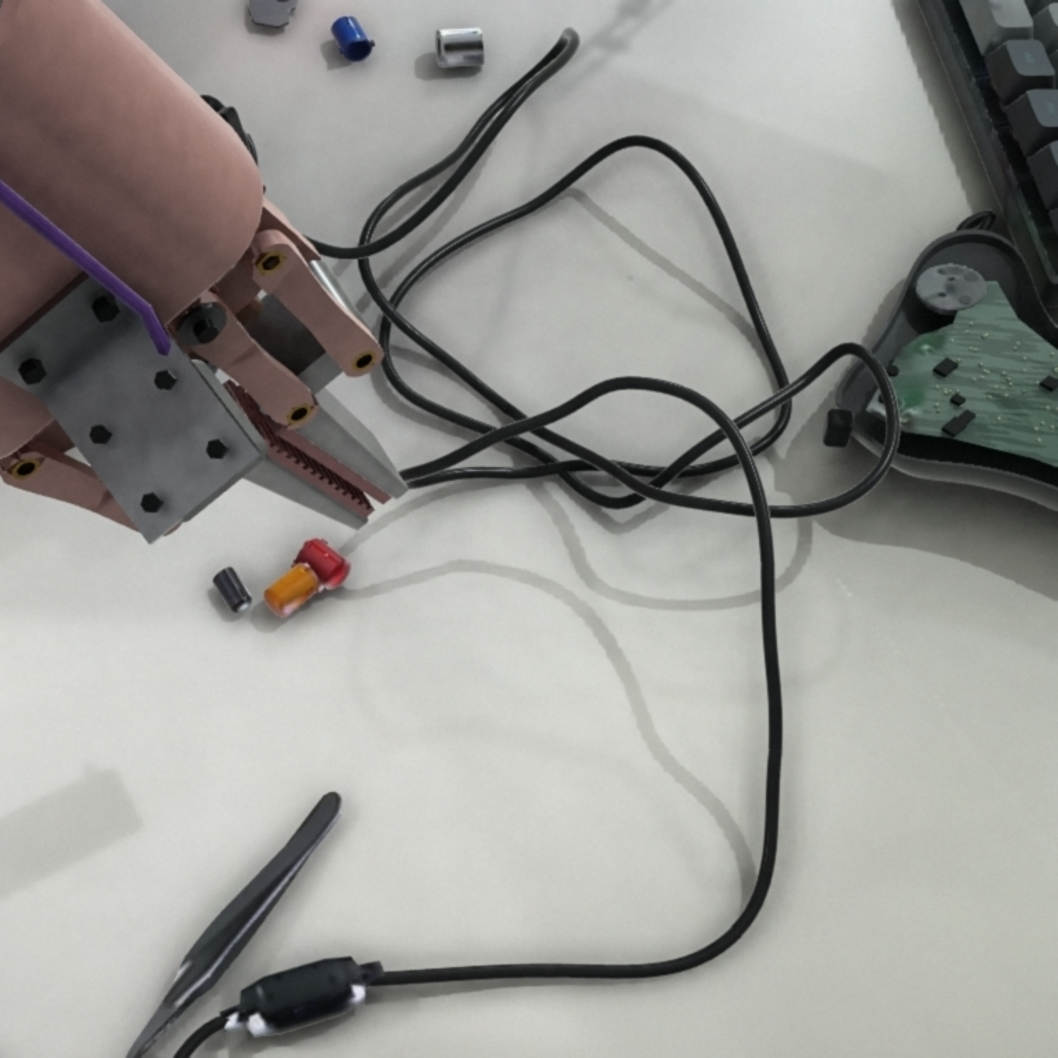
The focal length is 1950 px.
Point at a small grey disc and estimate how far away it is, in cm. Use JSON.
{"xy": [952, 294], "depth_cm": 61.9}
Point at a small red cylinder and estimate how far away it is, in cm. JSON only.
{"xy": [321, 562], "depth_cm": 58.0}
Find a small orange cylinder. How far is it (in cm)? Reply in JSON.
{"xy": [287, 586], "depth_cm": 57.5}
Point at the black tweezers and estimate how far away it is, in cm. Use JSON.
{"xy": [227, 938], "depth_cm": 51.9}
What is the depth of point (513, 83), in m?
0.702
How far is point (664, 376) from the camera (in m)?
0.629
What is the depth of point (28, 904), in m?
0.533
